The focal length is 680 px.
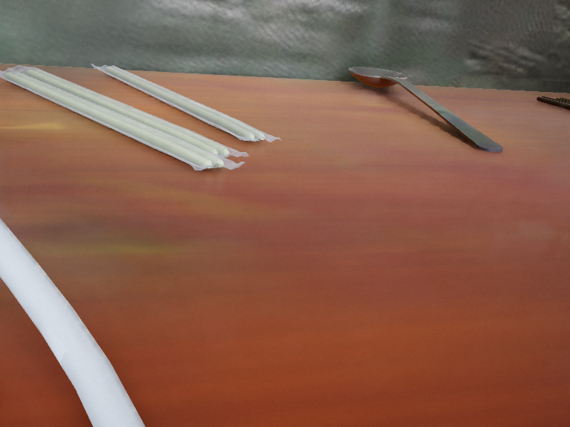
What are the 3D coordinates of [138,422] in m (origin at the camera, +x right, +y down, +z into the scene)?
(-0.014, 0.020, 0.065)

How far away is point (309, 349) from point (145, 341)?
2.6 cm

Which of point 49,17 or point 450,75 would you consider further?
point 450,75

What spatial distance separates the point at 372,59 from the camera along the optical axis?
0.535 metres

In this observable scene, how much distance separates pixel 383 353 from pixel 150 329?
0.126 ft

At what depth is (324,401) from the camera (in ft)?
0.317

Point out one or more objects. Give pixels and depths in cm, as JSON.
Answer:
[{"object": "wrapped chopsticks", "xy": [122, 121], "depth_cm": 25.6}, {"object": "small white lamp cable", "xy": [105, 410], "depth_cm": 6.6}, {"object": "long steel spoon", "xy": [363, 72], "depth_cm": 50.5}]

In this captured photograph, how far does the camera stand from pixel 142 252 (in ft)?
0.475

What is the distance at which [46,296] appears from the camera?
7.7 centimetres

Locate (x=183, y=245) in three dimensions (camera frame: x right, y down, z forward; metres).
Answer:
(-0.022, 0.007, 0.151)

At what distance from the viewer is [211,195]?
19.0 cm

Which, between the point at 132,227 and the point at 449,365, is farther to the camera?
the point at 132,227

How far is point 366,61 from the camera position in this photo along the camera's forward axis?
0.534 meters

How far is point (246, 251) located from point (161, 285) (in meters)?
0.026

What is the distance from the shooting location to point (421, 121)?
352 mm

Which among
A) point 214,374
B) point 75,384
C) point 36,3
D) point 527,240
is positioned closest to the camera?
point 75,384

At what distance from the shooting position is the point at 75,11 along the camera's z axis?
18.03 inches

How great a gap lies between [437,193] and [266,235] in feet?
0.244
